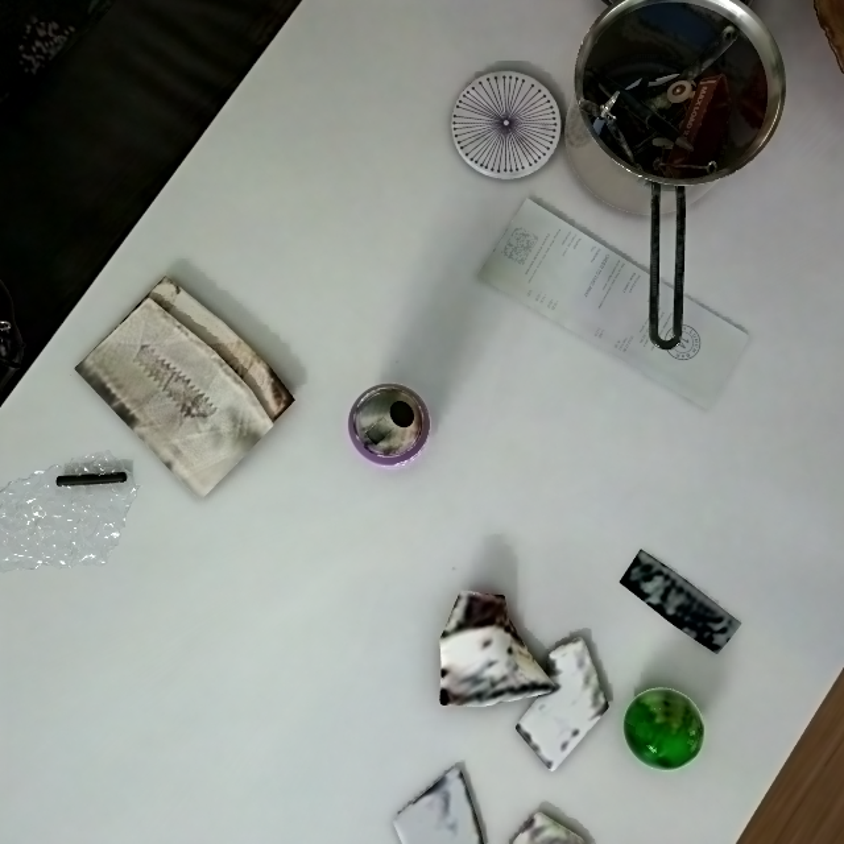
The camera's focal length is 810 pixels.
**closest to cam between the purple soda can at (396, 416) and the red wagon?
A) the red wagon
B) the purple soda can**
B

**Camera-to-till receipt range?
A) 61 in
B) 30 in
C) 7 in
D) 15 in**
B

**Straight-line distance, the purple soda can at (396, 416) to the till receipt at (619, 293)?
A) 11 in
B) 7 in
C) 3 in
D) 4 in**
A

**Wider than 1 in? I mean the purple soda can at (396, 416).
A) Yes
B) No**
A

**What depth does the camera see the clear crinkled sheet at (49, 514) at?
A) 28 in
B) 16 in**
A

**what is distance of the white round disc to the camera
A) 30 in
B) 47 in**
A

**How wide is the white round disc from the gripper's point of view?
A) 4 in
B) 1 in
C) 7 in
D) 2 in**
A

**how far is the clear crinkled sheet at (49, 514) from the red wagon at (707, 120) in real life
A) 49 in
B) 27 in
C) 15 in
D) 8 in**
B

